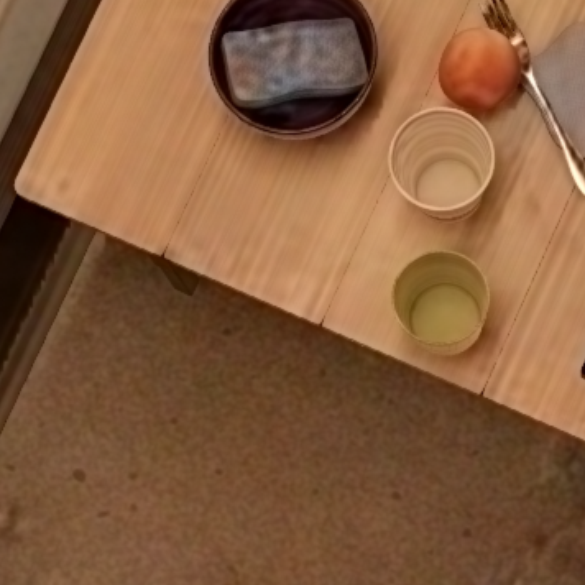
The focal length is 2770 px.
1. The blue sponge near <298, 58> is how far from the camera?
7.6 ft
2. The orange ball near <475, 68> is how far from the camera?
7.6 ft
3. Guess how far point <271, 142> is from the lens.
7.9 ft
4. Work out how far point <229, 114> is from the camera's viewpoint.
7.9 ft
5. From where this photo was taken, how far away is point <133, 76>?
7.9 ft
6. From where this photo was taken, how far away is point <574, 32>?
7.8 ft
7. How far does the camera sit from point <482, 184>?
7.4 ft
